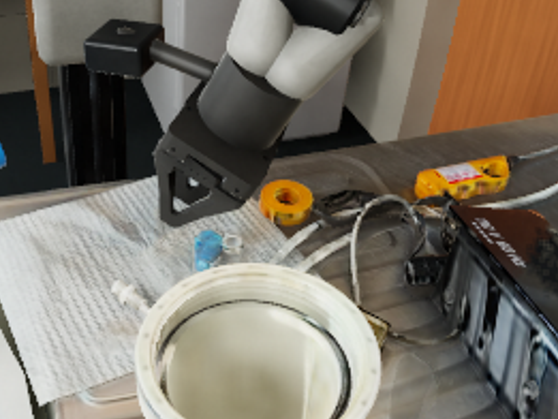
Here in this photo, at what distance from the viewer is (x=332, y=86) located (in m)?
2.203

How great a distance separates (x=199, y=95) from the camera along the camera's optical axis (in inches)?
15.88

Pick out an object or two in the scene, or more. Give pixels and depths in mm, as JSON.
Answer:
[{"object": "white filter housing", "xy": [266, 407], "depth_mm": 382}]

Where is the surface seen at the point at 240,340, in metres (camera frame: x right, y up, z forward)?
(-0.020, -0.072, 0.345)

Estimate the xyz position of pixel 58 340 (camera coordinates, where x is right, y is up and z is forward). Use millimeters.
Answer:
(-173, -109, 482)

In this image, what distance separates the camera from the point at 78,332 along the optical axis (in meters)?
0.492

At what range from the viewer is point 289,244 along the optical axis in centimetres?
58.9

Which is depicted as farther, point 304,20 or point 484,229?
point 484,229

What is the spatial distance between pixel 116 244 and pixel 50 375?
0.508ft

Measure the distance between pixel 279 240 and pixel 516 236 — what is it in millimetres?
221

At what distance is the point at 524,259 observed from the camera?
0.491 m

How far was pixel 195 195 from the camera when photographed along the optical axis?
0.475 meters

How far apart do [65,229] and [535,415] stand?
0.445 meters

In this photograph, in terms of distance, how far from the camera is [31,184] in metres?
1.997

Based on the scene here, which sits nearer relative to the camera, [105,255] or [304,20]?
[304,20]

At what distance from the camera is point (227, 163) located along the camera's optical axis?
1.231ft

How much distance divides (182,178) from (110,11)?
0.388 m

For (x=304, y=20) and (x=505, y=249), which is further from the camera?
(x=505, y=249)
